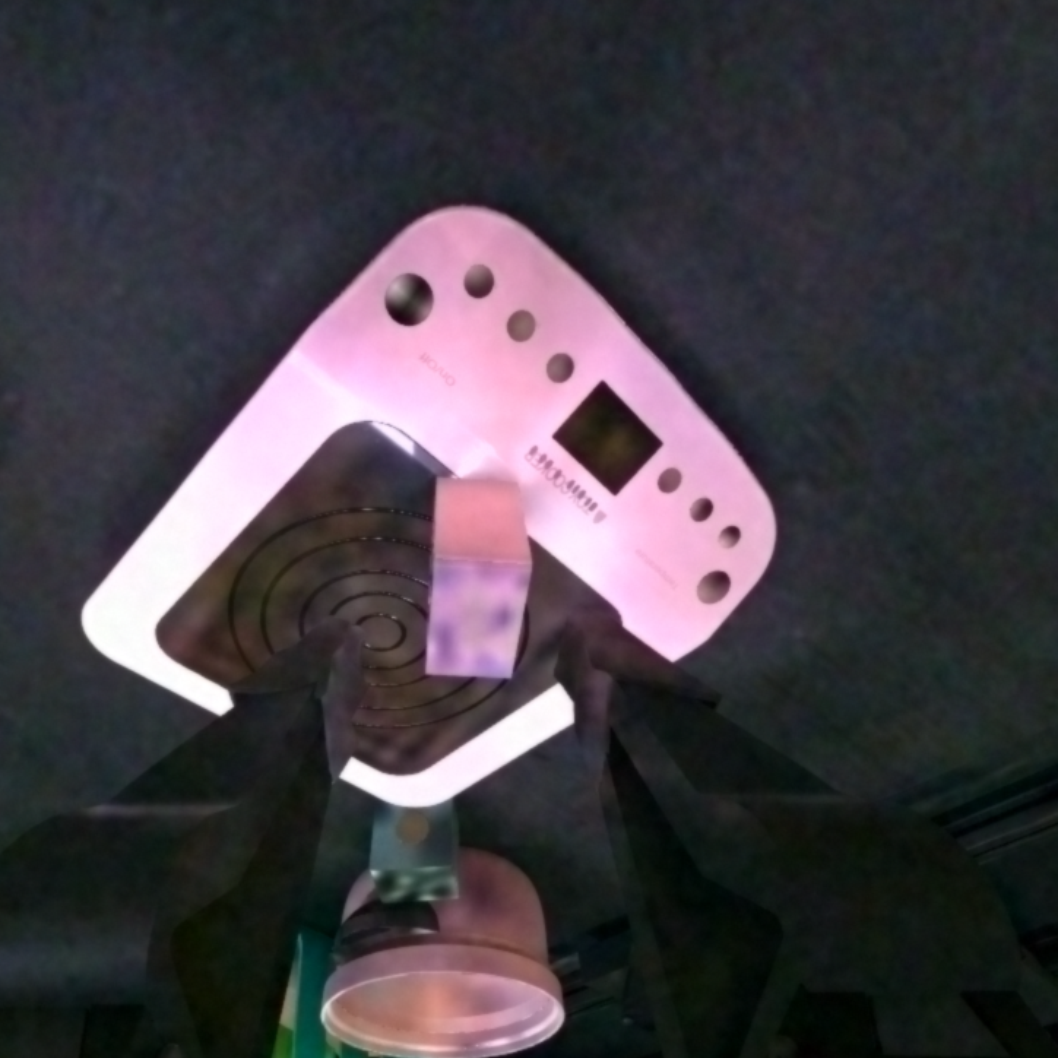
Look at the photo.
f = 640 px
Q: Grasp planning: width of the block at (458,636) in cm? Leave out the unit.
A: 2.3
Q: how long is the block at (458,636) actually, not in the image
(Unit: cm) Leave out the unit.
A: 5.0
